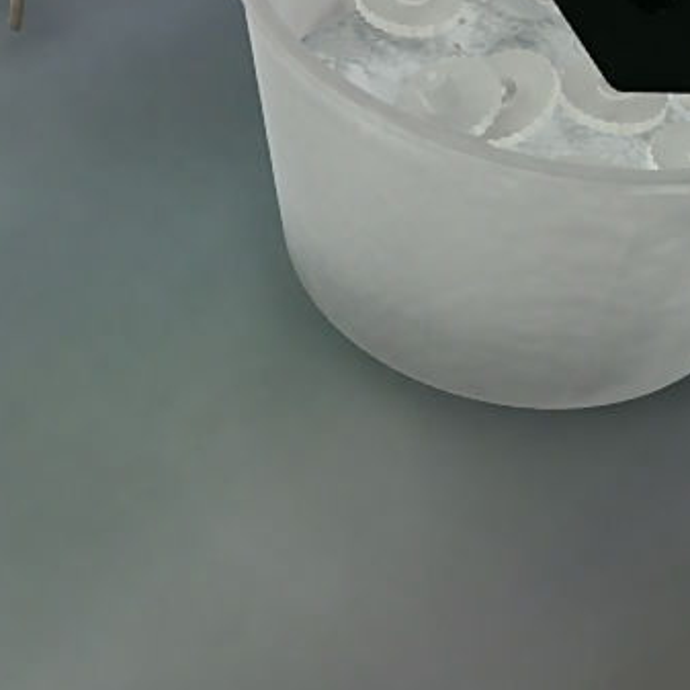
Is the white plastic gear at x=523, y=109 more than 4 inches from where the picture was taken? True or false?
True.
From the camera, how far is the spot at pixel x=586, y=269 in inches? A rough figure will do. Tell me briefly.
9 inches, roughly.
At what distance from the camera does the spot at pixel x=275, y=41 appear in inches? A rough figure will do. Tell me briefly.
Depth: 8 inches.
How much distance separates the camera from the spot at pixel x=441, y=320 in inches? A rough figure will do. Tell me briefly.
Looks like 9 inches.
How far away from the viewer does the spot at pixel x=375, y=291 sit in inches? A rough figure will do. Tell me briefly.
I'd say 9 inches.
Which is more close to camera, the spot at pixel x=287, y=60 or the spot at pixel x=611, y=146? Tell me briefly.
That would be the spot at pixel x=287, y=60.
Need depth of the spot at pixel x=408, y=318 from the camera. Answer in inches. A rough figure will do. Tell me briefly.
Approximately 9 inches.
